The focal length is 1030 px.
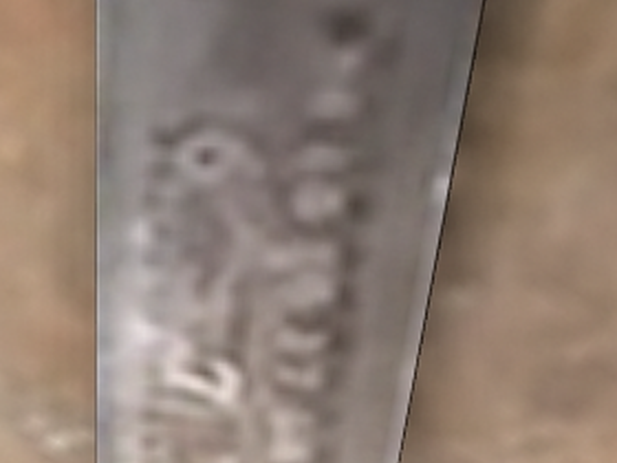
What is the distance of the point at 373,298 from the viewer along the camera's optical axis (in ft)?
0.336

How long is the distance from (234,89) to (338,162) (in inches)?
0.46

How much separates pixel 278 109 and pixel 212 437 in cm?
3.7

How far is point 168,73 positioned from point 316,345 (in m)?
0.032

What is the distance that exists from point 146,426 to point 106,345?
11 mm

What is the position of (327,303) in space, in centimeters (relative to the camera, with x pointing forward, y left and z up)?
(10.2, -0.2, -0.7)

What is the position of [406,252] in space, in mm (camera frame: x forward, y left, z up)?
(100, -9, -2)

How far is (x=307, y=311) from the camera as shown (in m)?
0.103

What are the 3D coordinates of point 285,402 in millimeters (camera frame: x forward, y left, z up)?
(107, 2, -18)

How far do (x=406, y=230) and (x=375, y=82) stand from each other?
0.015 meters

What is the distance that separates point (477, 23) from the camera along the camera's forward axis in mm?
91

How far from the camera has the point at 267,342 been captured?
0.341ft

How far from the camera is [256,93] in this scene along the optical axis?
0.092 meters

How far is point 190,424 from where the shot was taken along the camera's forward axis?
0.108 m

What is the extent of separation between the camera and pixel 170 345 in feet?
0.339

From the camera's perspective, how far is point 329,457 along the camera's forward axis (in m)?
0.111

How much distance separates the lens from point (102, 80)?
9.1 centimetres
